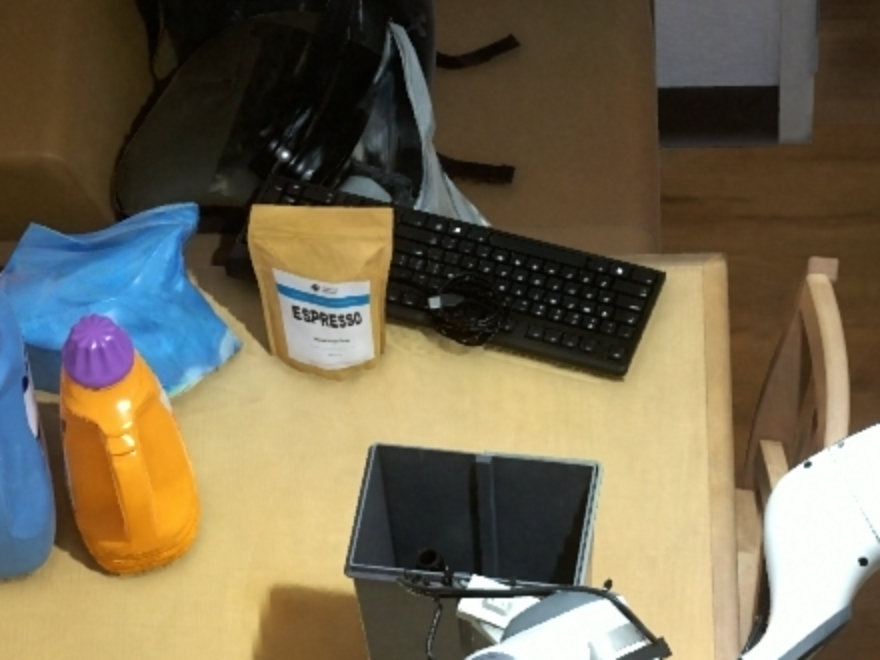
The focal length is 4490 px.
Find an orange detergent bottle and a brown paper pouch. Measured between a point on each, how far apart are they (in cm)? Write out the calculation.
Orange detergent bottle: pixel (109, 447), depth ≈ 440.9 cm
Brown paper pouch: pixel (323, 313), depth ≈ 461.5 cm
Offset in the image plane ≈ 25.2 cm
Depth offset = 461.5 − 440.9 = 20.6 cm
Straight-line distance = √(offset in the image plane² + depth offset²) = √(25.2² + 20.6²) = 32.5 cm
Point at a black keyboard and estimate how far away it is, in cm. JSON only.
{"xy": [453, 273], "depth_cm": 471.3}
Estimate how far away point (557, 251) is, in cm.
472.3
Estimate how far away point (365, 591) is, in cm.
416.2
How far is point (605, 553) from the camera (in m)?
4.54
